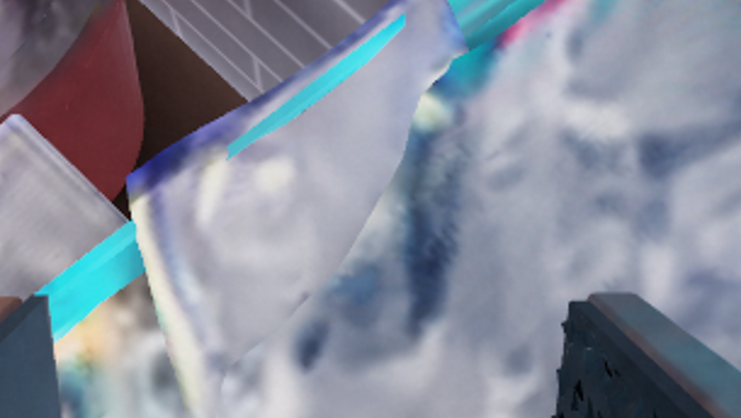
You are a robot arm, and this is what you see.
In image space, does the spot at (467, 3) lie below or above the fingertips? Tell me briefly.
The spot at (467, 3) appears above the fingertips in the image.
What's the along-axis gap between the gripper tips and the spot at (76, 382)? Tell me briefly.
5.3 centimetres.
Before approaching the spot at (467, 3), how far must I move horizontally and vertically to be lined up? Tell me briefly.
Approximately 3.2 centimetres right and 4.4 centimetres up.
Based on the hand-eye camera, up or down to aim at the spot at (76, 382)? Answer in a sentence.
It's down.
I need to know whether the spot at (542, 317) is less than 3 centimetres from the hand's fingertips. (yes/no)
No.
